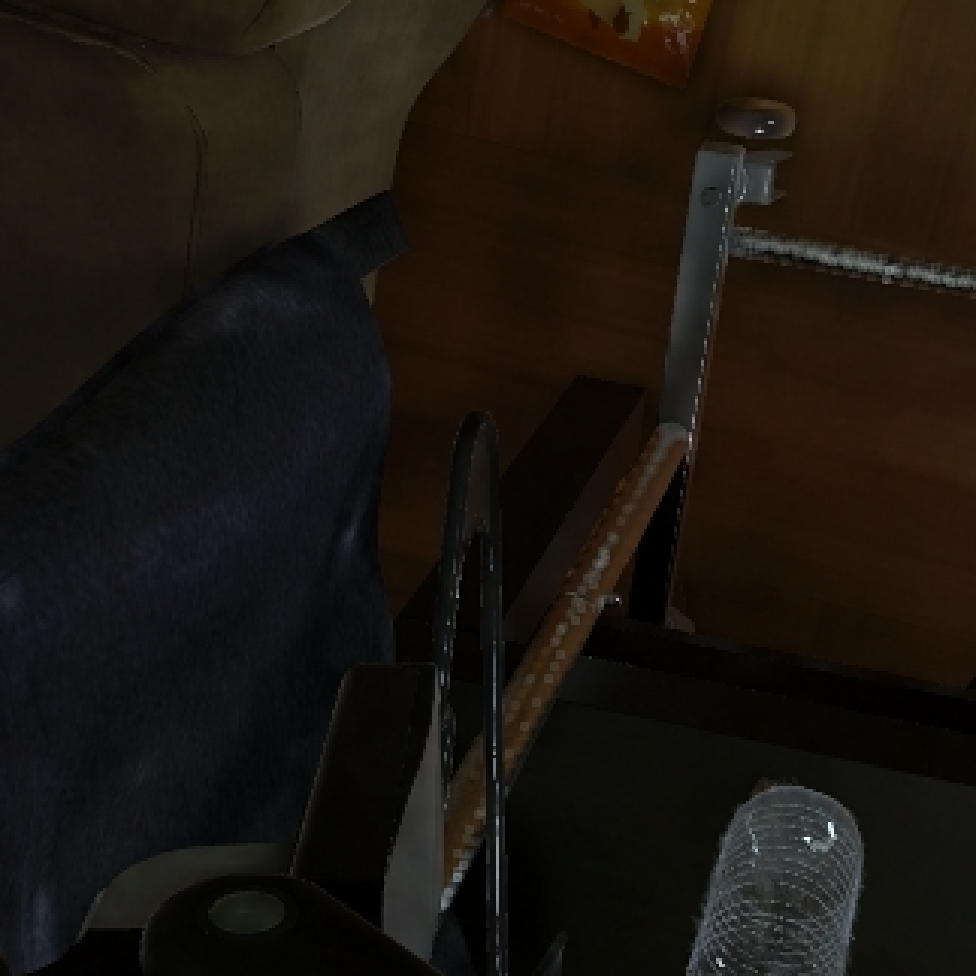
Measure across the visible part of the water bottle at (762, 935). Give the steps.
Real size ≈ 7.1 cm
Edge pixels: (692, 919), (854, 957)
Size in the image = √((854 − 692)² + (957 − 919)²) = 166 px
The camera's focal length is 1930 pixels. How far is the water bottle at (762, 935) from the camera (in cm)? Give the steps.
Depth = focal length × real size ÷ size in the image = 1930 × 7.1 ÷ 166 = 82.5 cm
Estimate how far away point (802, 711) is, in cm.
93.6
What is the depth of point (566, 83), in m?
1.260
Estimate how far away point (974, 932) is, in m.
0.923
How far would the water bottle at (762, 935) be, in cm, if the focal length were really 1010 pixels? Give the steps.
Depth = focal length × real size ÷ size in the image = 1010 × 7.1 ÷ 166 = 43.2 cm
